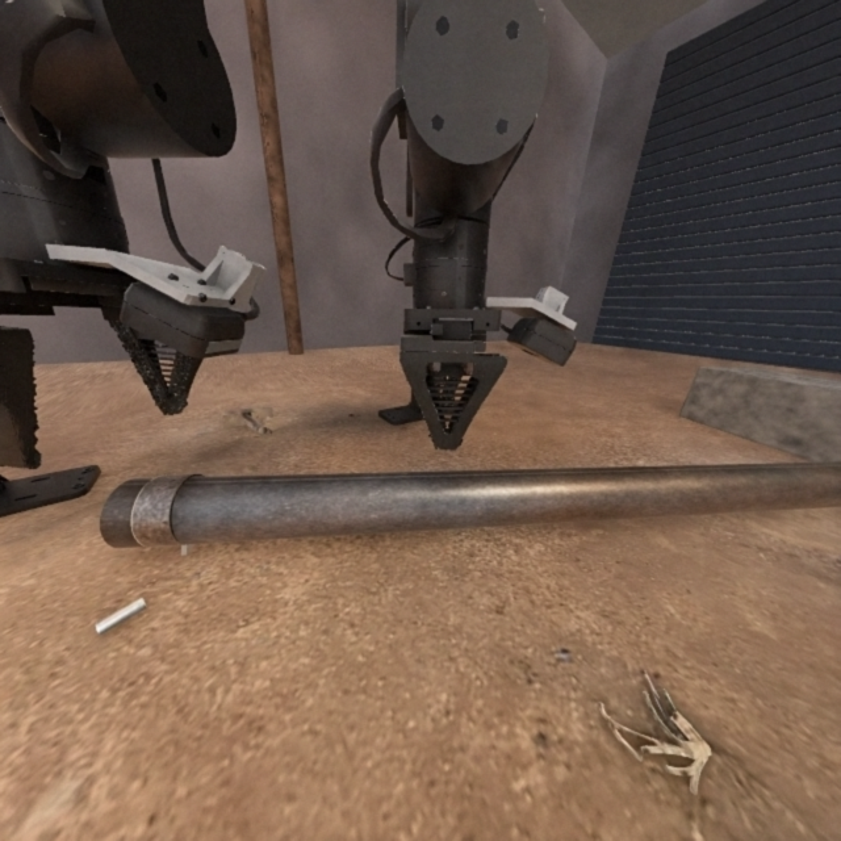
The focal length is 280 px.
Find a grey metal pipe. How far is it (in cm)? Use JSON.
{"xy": [317, 505], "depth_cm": 23.9}
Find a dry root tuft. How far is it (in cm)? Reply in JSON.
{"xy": [695, 750], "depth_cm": 13.9}
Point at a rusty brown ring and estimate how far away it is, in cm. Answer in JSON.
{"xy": [155, 507], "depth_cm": 21.9}
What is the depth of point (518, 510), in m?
0.267
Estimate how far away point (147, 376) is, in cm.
22.7
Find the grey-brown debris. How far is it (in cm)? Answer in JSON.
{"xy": [256, 415], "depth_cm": 52.1}
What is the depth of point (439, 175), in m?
0.132
